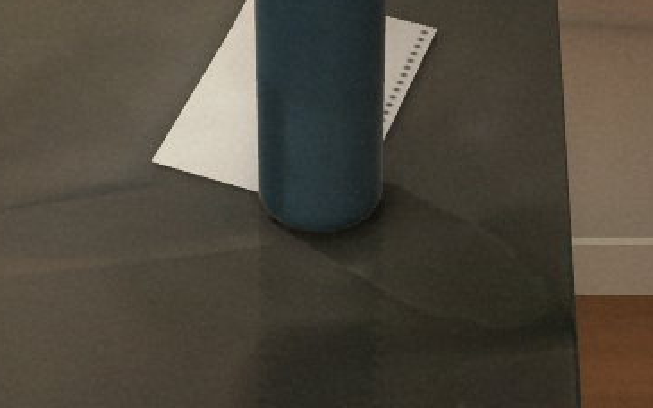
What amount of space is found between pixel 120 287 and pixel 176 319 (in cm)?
4.0

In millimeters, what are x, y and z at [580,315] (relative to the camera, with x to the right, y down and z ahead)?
(268, 118, 2367)

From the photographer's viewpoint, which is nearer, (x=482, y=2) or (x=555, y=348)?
(x=555, y=348)

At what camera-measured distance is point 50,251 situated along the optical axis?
1.23m

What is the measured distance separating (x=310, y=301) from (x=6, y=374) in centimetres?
16.6

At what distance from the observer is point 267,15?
45.52 inches

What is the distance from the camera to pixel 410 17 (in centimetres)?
139.7

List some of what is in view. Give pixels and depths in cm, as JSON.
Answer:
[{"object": "blue bottle", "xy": [328, 129], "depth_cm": 118.8}]

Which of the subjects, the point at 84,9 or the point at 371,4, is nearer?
the point at 371,4

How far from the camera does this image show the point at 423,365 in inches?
45.61

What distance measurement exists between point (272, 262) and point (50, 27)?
0.26m

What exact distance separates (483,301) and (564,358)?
0.06 meters

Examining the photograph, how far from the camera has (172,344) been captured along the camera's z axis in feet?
3.84

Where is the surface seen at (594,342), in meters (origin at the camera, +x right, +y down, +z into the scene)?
(0.280, 0.145, 2.336)

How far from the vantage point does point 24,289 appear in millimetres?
1203

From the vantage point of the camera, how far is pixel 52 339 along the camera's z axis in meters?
1.17

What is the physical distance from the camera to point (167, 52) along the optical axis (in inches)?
53.85
